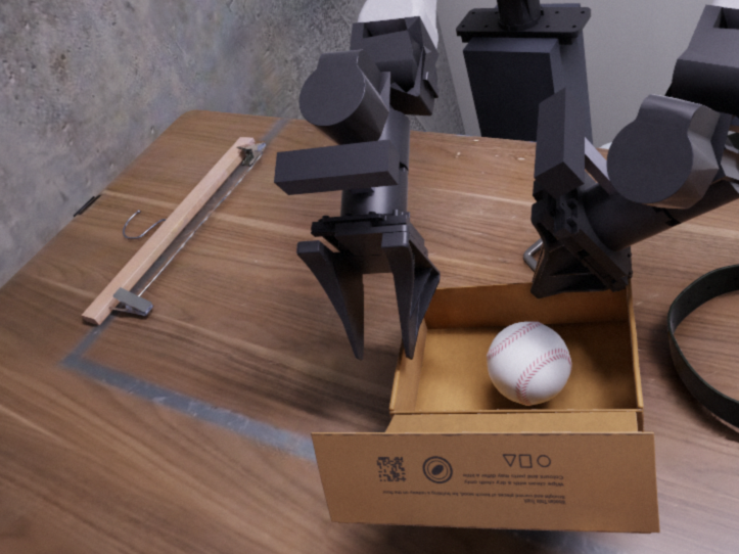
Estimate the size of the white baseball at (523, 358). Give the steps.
Actual size ≈ 7.0 cm
Edge pixels: (498, 333), (558, 393)
Apparent size = sqrt((558 - 498)^2 + (393 - 333)^2) = 85 px
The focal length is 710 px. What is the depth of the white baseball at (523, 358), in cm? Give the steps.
Distance from the camera = focal length * actual size / apparent size = 710 * 7.0 / 85 = 58.5 cm
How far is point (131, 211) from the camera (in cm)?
103.7
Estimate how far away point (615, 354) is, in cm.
64.4
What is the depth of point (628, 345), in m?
0.646
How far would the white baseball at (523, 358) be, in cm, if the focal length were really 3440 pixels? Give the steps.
Distance from the camera = focal length * actual size / apparent size = 3440 * 7.0 / 85 = 283.3 cm
